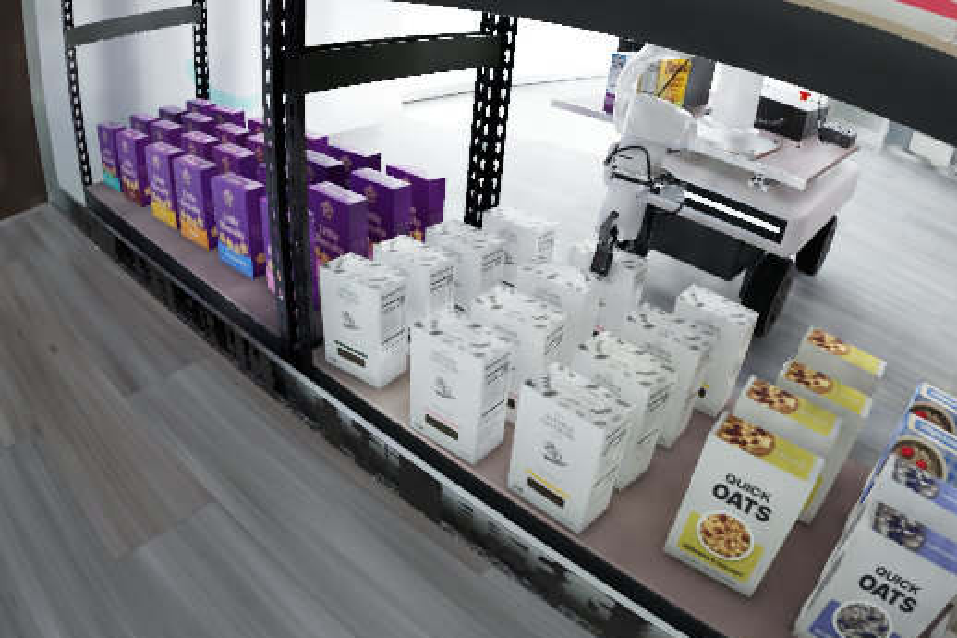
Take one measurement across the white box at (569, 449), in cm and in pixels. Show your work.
True size ≈ 13.6 cm
Edges: (515, 433), (620, 464)
Size in the image = sqrt((620 - 515)^2 + (464 - 433)^2) = 109 px
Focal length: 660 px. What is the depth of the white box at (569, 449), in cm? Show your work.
Depth = focal length * true size / size in the image = 660 * 13.6 / 109 = 82.3 cm
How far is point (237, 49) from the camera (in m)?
1.894
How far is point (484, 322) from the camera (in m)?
0.912
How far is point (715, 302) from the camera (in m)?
0.986
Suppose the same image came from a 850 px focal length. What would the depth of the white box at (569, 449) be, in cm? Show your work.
Depth = focal length * true size / size in the image = 850 * 13.6 / 109 = 106.1 cm
